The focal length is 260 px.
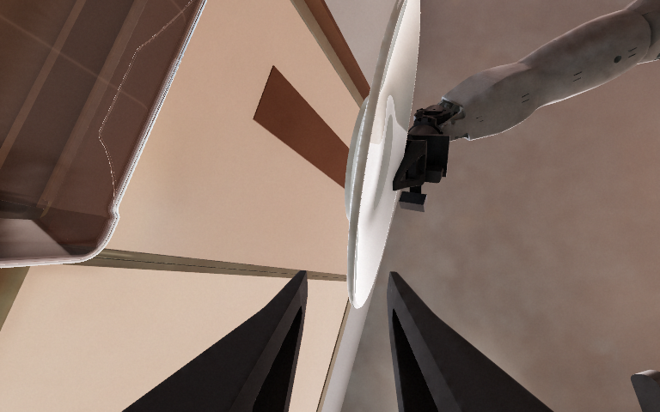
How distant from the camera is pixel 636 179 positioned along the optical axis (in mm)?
1200

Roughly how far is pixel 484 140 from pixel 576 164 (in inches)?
17.60

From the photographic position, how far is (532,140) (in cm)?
144.6

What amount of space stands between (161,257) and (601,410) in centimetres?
172.0

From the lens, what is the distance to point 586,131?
1339 mm

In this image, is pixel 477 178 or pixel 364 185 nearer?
pixel 364 185

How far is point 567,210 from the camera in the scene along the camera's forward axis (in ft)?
4.228

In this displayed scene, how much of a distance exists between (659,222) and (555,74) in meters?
1.331

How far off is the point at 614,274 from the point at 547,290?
25.8cm

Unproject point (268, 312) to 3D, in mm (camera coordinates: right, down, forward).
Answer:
(-19, 32, 79)

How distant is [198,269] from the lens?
1.944 ft

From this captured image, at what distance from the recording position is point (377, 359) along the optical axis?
1.519m

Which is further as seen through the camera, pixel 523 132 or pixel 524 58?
pixel 523 132

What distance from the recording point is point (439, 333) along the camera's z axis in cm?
6.6

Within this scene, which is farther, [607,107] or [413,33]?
[607,107]

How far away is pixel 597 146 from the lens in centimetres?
130.1

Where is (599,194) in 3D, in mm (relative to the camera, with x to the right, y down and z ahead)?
(1302, -56, 1248)
